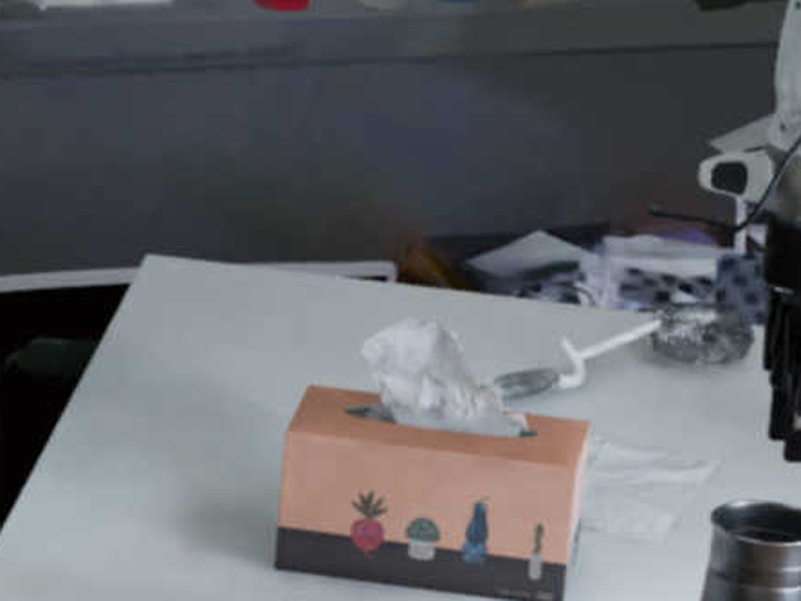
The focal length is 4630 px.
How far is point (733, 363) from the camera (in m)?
4.341
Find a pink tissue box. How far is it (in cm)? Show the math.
Pixel: (446, 499)
Edges: (281, 475), (580, 515)
Size in pixels = sqrt((580 - 281)^2 + (515 - 475)^2) = 302 px
Actual size: about 24.3 cm
Depth = focal length * actual size / size in pixels = 4630 * 24.3 / 302 = 372.5 cm
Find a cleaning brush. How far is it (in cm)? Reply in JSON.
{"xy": [697, 345], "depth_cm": 429.3}
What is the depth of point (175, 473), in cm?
393.4
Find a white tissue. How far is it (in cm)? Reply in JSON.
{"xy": [646, 480], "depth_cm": 402.3}
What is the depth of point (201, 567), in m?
3.741
